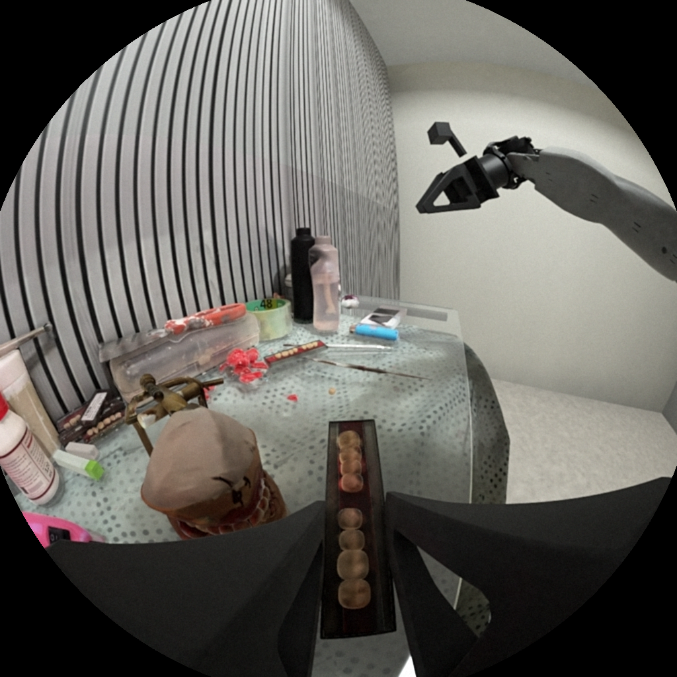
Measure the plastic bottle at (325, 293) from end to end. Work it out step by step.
Real size ≈ 15.5 cm
Edge pixels: (322, 236), (328, 332)
Size in the image = √((328 - 322)² + (332 - 236)²) = 96 px
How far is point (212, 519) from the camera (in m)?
0.071
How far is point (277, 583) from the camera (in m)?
0.017
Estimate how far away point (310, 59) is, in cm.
40.3
